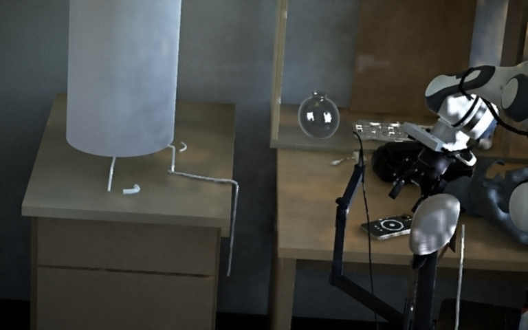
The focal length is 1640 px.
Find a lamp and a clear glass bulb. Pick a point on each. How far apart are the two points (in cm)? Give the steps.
Lamp: at (127, 62), depth ≈ 394.8 cm
Clear glass bulb: at (322, 122), depth ≈ 432.0 cm
Offset in the image plane ≈ 50.0 cm
Depth offset = 432.0 - 394.8 = 37.2 cm
Straight-line distance = √(offset in the image plane² + depth offset²) = √(50.0² + 37.2²) = 62.3 cm
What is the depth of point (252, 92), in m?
4.60
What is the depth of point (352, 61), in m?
4.56
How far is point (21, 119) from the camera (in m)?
4.63
